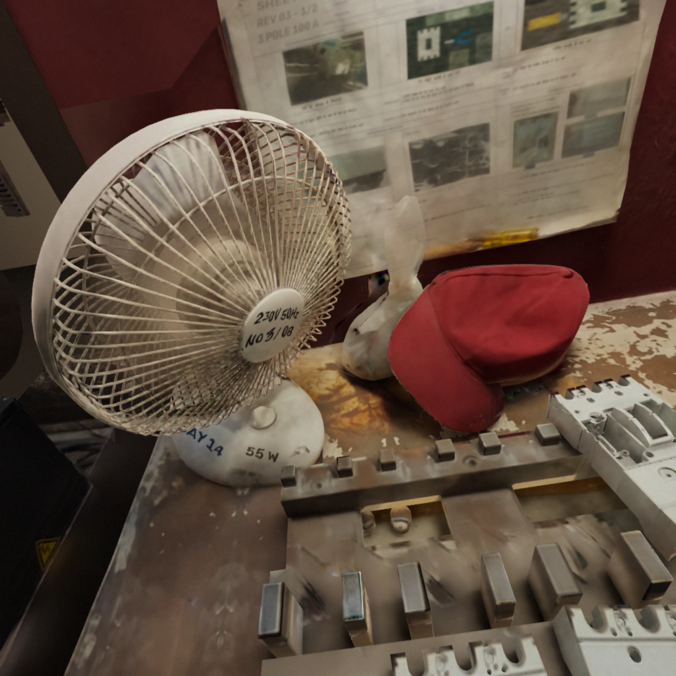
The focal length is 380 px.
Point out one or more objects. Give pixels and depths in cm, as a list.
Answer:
- red cap (535,321): 42.0 cm

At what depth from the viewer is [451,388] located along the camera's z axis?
1.365ft

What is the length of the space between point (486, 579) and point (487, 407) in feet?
0.712

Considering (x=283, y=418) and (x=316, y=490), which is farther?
(x=283, y=418)

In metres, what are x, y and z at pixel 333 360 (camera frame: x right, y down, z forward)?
(-0.006, 0.033, 0.574)

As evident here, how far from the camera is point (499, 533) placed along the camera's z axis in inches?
12.04

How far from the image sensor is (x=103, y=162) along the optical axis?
0.202 m

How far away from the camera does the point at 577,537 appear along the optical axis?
0.967 ft

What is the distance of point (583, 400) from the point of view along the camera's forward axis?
1.060ft

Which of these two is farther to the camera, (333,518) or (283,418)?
(283,418)

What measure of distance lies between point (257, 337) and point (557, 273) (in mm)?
344

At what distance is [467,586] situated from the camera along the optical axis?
280mm

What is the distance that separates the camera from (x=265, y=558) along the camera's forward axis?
1.178ft

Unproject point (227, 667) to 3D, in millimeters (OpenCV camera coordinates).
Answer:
(-86, 256, 298)

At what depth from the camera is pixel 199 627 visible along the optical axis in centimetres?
32.3

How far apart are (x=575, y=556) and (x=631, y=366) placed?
0.305m

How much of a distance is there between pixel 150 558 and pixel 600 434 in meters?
0.427
